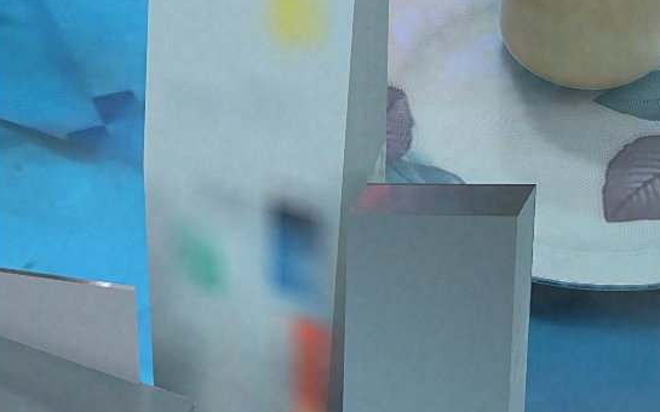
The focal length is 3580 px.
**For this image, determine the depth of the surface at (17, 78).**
5.2 feet.

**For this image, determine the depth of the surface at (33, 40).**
5.3 feet.

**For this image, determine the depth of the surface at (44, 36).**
5.3 feet.

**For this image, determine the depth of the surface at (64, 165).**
5.1 feet.

